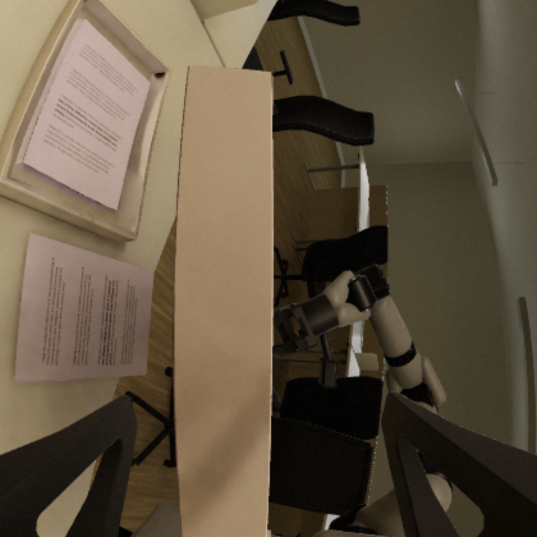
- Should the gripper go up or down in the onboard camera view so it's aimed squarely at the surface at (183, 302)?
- up
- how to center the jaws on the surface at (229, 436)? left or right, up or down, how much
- left by 1.3 centimeters / down by 3.9 centimeters
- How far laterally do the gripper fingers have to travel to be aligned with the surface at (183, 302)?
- left by 3.2 centimeters
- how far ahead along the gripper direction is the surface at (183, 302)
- 5.2 centimeters
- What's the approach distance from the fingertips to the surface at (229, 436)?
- 2.6 centimeters
